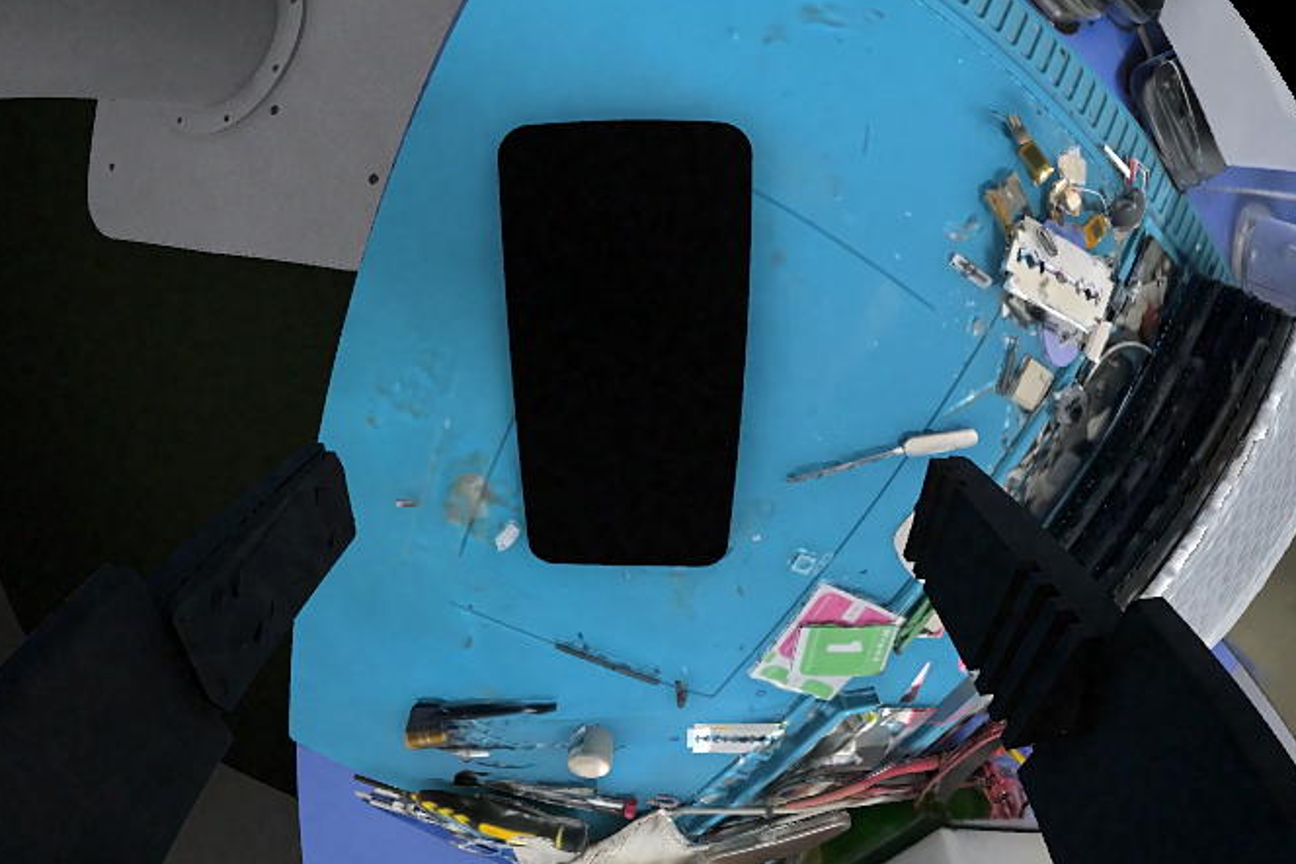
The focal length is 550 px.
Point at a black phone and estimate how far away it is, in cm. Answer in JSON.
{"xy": [617, 240], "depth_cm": 12.3}
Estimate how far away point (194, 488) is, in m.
1.091
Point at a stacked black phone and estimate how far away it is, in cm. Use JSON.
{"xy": [1109, 568], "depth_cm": 11.8}
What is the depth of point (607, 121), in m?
0.109
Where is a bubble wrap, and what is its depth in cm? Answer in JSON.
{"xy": [1203, 593], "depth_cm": 9.2}
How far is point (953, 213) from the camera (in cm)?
11.5
